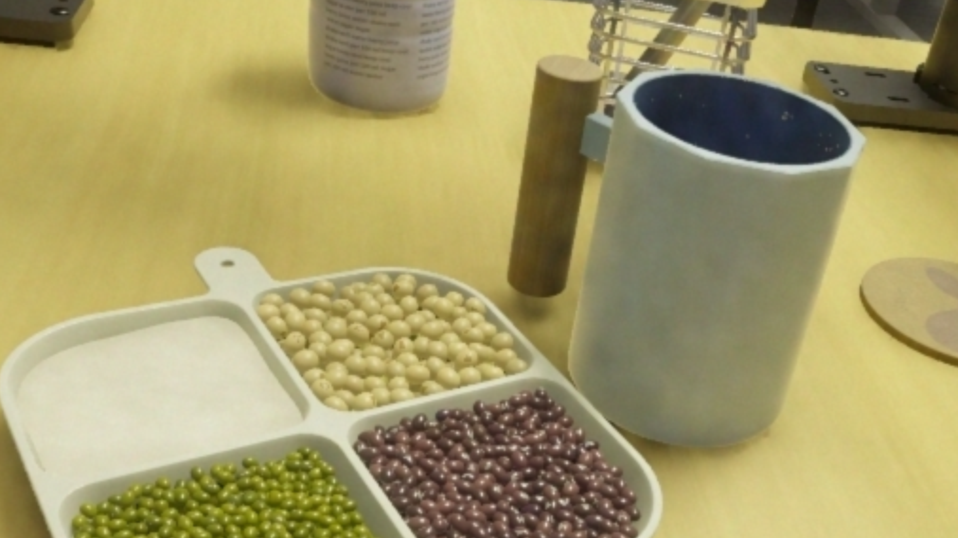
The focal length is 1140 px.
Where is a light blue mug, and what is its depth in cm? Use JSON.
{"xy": [688, 252], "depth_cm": 35.5}
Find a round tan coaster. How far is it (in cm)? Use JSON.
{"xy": [919, 288], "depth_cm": 51.3}
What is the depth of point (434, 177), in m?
0.538
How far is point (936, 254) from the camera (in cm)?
55.7
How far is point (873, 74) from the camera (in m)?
0.726
